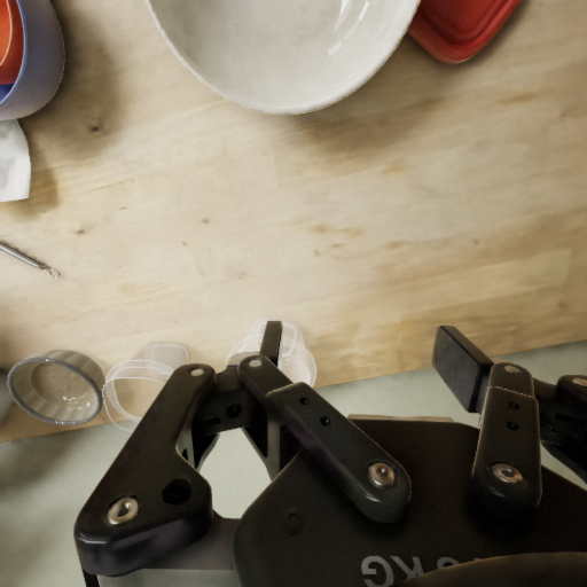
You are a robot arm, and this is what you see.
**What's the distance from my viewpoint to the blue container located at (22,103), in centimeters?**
It's roughly 20.5 cm from the lens.

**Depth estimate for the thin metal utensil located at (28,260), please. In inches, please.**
Maybe 11.1 in.

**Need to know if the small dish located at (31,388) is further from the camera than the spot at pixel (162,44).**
yep

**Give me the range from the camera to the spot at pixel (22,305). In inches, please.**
Somewhere near 12.1 in.

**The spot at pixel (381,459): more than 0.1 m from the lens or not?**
nope

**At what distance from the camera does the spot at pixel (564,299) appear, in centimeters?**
It's about 29.2 cm away.

